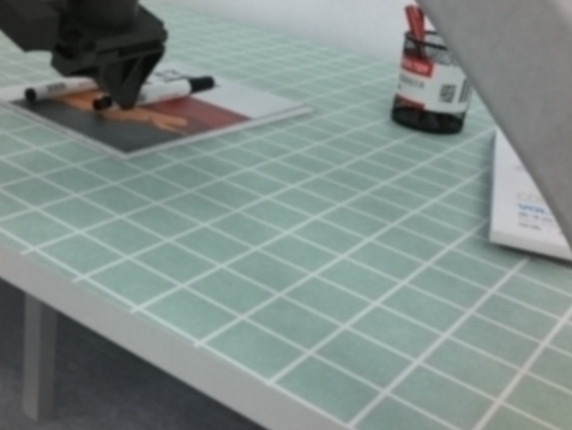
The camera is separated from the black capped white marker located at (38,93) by 73.7 centimetres.
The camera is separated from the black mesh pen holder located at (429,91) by 82.4 centimetres.
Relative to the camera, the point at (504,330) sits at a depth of 48.5 centimetres.
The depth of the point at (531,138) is 26.4 centimetres.
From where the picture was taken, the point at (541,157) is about 26.2 centimetres away.
